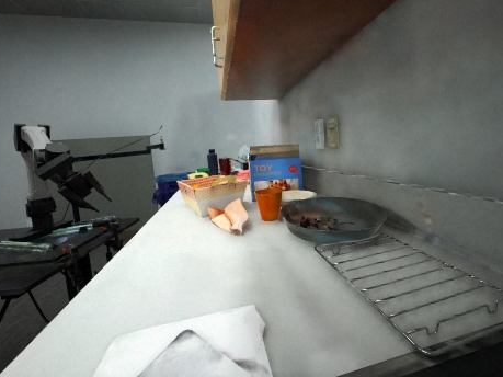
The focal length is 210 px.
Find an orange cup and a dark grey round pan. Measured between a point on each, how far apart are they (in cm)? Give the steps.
Orange cup: pixel (272, 208), depth ≈ 57.3 cm
Dark grey round pan: pixel (353, 215), depth ≈ 56.9 cm
Difference across the image ≈ 21.9 cm
Depth difference = 57.3 − 56.9 = 0.4 cm
Total distance = √(difference across the image² + depth difference²) = √(21.9² + 0.4²) = 21.9 cm
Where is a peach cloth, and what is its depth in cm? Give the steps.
Pixel: (229, 218)
Edges: (213, 224), (247, 214)
Span in pixels = √((247 − 213)² + (224 − 214)²) = 35 px
Actual span ≈ 10.1 cm
Distance from the camera = focal length × actual span / span in pixels = 210 × 10.1 / 35 = 60.6 cm
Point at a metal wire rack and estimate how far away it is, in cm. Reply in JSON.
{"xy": [443, 320], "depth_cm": 21.8}
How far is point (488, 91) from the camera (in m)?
0.316
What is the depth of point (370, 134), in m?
0.561
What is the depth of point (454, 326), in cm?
22.6
